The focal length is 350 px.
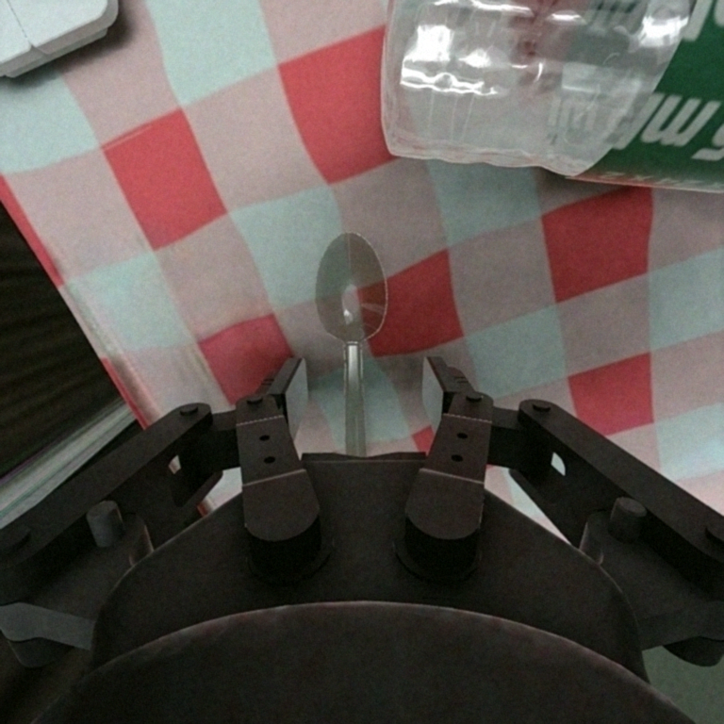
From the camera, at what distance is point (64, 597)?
0.061 metres

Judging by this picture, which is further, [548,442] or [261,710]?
[548,442]

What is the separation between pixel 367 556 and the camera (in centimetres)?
6.0

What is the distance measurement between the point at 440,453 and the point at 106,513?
0.068 m

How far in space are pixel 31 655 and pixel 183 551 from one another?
0.117ft

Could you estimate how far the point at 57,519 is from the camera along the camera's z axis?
0.068 meters

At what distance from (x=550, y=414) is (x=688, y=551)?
0.044 m

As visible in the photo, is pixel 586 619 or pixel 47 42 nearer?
pixel 586 619

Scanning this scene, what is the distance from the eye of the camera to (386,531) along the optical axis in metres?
0.065

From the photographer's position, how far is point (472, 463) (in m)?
0.073

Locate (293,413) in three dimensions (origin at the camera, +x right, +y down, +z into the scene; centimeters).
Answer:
(-2.5, 1.9, 13.1)

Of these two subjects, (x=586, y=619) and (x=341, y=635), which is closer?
(x=341, y=635)

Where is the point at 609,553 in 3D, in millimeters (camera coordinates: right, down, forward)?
(47, 36, 67)

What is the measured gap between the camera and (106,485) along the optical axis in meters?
0.076

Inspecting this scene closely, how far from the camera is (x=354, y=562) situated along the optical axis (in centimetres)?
5.9

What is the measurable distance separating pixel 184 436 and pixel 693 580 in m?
0.111

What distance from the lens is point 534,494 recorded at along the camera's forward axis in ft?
0.331
